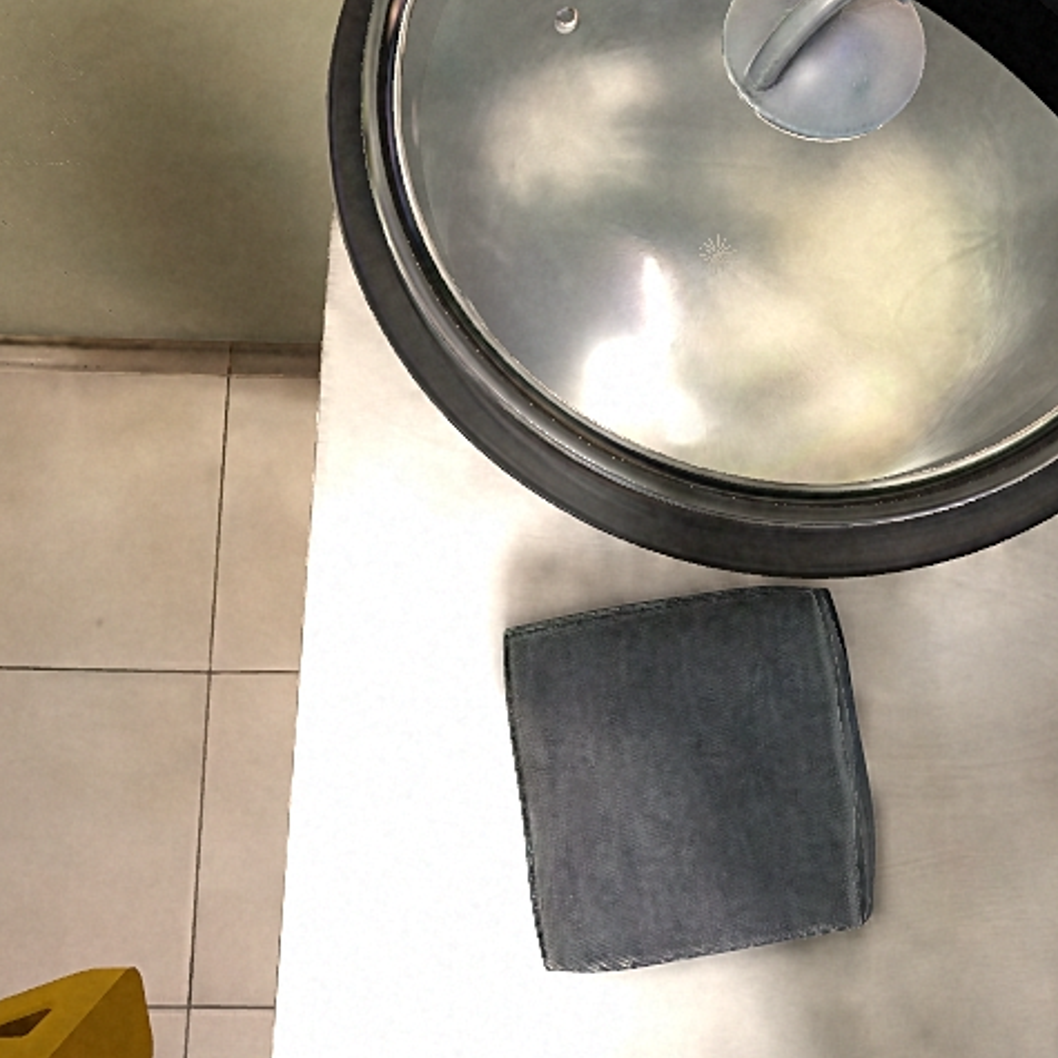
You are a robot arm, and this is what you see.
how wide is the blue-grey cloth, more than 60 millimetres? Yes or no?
yes

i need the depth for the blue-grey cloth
It's about 379 millimetres away.

